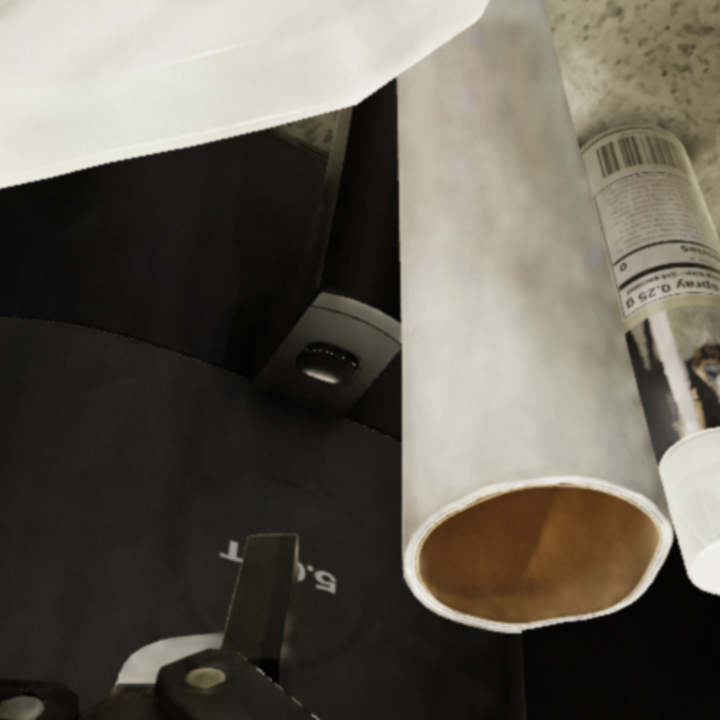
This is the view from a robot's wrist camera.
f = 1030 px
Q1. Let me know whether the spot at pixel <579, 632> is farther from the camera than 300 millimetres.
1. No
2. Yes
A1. 2

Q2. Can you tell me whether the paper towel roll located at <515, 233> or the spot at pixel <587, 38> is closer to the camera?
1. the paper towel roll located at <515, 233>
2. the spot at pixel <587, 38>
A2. 1

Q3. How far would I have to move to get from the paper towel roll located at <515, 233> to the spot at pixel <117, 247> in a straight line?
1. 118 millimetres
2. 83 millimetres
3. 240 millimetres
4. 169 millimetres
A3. 4

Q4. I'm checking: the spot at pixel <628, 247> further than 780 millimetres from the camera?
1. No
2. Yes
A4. 1

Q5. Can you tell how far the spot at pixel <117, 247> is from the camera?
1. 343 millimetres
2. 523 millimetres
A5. 1

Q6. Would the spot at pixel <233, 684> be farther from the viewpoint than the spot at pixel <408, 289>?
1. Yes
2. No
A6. 2

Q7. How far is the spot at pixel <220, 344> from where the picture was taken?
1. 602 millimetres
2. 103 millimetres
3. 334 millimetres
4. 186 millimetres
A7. 3

